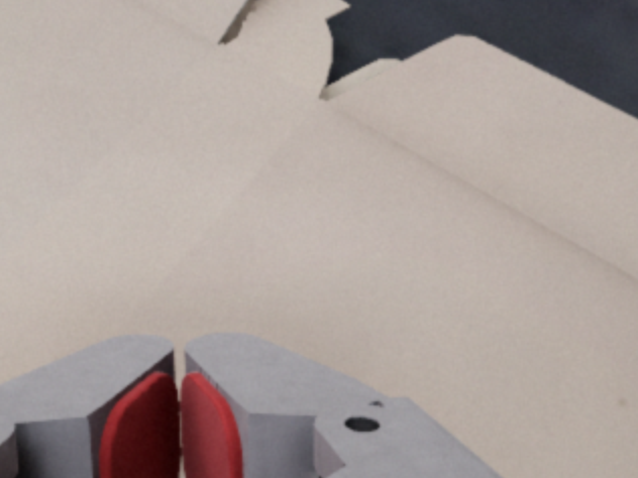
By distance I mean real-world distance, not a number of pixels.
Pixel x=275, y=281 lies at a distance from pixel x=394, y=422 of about 159 millimeters.
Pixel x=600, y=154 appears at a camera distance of 304 millimeters.
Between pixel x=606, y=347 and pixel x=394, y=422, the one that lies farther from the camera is pixel x=606, y=347.
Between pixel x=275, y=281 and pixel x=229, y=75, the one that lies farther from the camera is pixel x=229, y=75.
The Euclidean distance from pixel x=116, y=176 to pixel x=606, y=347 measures 203 millimeters.
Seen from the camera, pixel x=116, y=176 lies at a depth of 292 millimeters.
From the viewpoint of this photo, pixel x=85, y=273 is 270 millimeters away.
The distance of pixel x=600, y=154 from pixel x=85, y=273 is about 212 millimeters.
